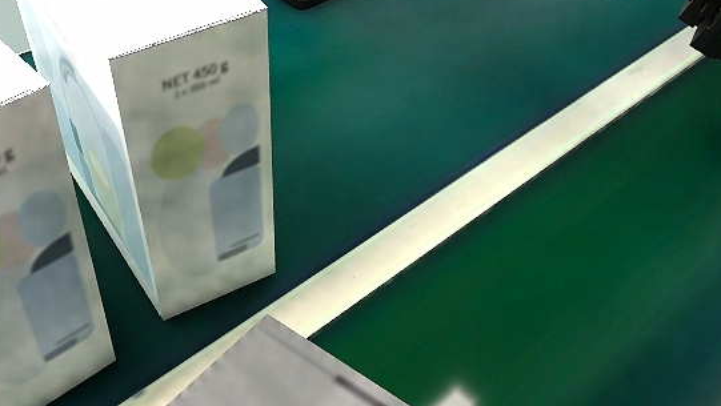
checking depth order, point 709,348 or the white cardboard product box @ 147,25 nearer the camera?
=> the white cardboard product box @ 147,25
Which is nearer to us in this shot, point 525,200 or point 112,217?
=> point 112,217
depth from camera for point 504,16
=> 0.858 meters
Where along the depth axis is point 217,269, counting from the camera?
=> 0.543 meters
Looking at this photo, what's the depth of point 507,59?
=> 0.802 meters
